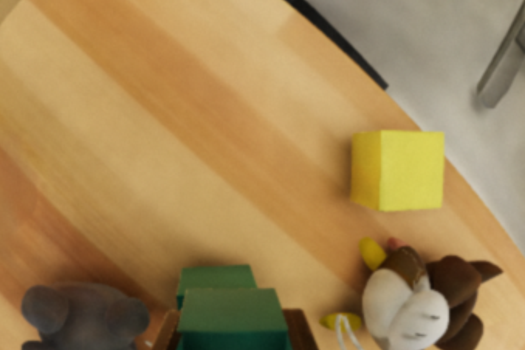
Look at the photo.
tcp to the yellow block seen at (418, 160) along the approach axis, how far 22mm from the fingertips.
Per the end effector's camera, does it need to go up or down to point at the yellow block seen at (418, 160)? Up.
how much left or right till im lined up with the yellow block seen at (418, 160) Estimate: 70mm right.
